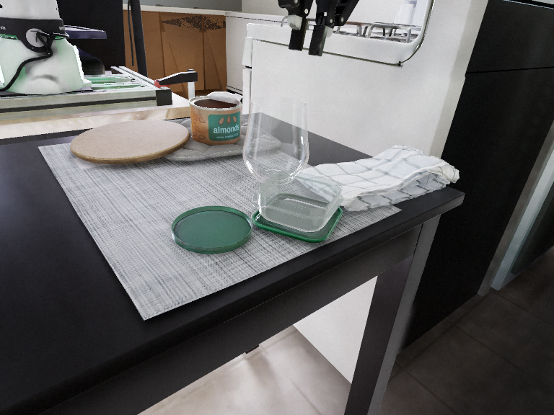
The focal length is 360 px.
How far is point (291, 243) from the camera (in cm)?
37.3
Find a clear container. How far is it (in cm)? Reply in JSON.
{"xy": [308, 202], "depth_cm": 43.8}
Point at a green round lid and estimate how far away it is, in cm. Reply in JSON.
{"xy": [231, 223], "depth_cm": 39.4}
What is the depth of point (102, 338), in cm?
25.6
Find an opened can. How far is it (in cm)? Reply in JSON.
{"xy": [217, 122], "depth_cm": 56.6}
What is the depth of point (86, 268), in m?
0.321
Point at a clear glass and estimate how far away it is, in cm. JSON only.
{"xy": [283, 145], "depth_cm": 44.3}
